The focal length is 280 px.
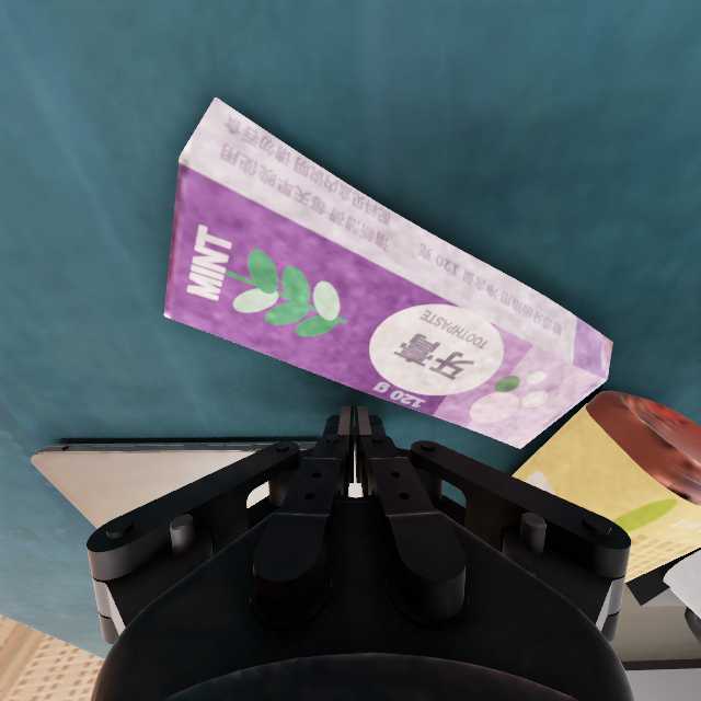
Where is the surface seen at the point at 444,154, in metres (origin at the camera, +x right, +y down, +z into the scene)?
(0.032, -0.068, 0.097)

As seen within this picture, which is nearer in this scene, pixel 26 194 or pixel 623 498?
pixel 26 194

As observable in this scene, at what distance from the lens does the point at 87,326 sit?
0.435 feet

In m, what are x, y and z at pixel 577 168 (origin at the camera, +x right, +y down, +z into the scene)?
(0.081, -0.065, 0.100)

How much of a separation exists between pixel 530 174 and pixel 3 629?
3.564 ft

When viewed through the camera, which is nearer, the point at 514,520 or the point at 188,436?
the point at 514,520

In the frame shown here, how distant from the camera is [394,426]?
0.171m

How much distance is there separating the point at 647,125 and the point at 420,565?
148 mm

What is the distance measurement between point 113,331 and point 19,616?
0.504m

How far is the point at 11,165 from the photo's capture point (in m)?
0.098

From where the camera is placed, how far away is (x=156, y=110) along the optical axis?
0.090 meters

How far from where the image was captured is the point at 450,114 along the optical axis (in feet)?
0.300

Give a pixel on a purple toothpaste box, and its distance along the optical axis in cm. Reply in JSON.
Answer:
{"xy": [348, 312], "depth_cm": 10.4}

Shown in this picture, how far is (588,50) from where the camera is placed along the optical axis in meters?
0.084

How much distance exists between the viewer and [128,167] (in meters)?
0.099

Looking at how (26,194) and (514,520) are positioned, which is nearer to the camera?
(514,520)

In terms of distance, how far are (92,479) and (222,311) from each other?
0.163 metres

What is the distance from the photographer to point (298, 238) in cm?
8.9
